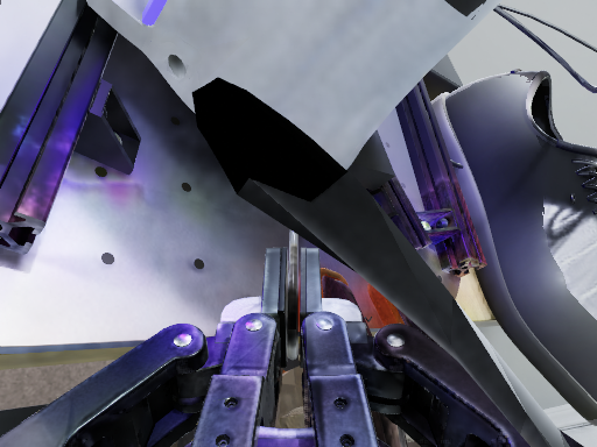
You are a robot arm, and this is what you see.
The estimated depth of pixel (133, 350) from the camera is 11.6 cm.
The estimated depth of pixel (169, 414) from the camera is 12.4 cm.
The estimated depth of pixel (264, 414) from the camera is 10.3 cm.
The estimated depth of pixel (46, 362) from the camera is 17.2 cm.
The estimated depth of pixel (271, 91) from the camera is 19.0 cm.
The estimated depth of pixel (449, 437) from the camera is 10.9 cm.
